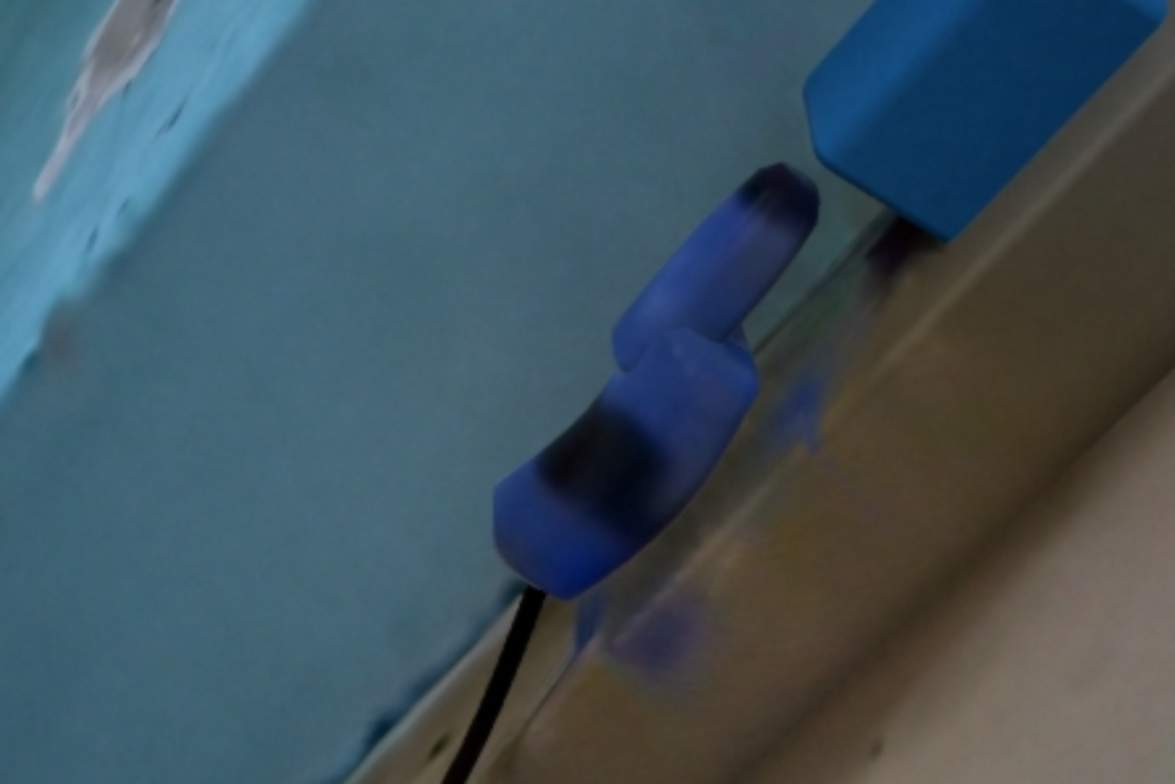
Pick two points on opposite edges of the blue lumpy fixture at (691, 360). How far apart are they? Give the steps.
Physical size ≈ 8.6 cm
Opposite edges: (527, 584), (817, 189)
Apparent size = √((817 − 527)² + (584 − 189)²) = 490 px
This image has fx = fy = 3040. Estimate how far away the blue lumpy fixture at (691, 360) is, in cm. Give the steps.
Distance = focal length × physical size ÷ apparent size = 3040 × 8.6 ÷ 490 = 53.4 cm
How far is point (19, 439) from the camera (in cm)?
58.3
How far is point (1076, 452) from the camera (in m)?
0.532
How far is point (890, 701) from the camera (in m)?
0.548
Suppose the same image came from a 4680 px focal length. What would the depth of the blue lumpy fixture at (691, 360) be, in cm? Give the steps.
Distance = focal length × physical size ÷ apparent size = 4680 × 8.6 ÷ 490 = 82.1 cm
